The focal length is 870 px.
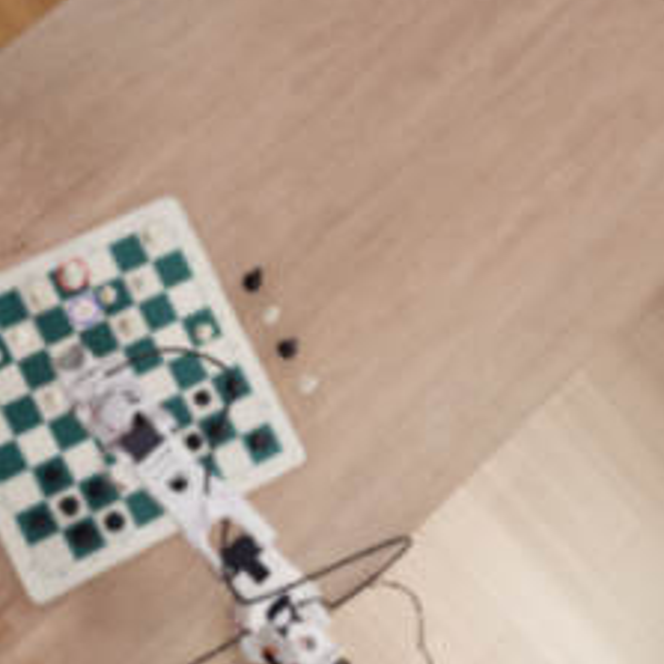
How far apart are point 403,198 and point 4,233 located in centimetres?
48.9

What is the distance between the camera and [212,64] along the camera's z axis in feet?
3.526

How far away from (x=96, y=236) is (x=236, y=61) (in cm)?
28.5

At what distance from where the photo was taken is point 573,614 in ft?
6.272

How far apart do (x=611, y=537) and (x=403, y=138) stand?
1188mm

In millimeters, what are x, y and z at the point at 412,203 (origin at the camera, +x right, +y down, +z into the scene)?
(94, -160, 1124)

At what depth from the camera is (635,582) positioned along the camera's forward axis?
1.964 m

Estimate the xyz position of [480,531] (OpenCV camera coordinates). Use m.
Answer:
(0.301, 0.418, 1.880)

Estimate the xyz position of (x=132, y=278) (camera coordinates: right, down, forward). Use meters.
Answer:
(-0.236, -0.063, 1.003)

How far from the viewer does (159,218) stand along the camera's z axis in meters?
1.023

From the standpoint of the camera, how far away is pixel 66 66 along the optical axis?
1.021 metres

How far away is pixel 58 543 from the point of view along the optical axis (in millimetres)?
934

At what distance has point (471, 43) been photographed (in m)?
1.182

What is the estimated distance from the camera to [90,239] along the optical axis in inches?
39.19

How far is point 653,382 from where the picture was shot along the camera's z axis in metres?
2.050
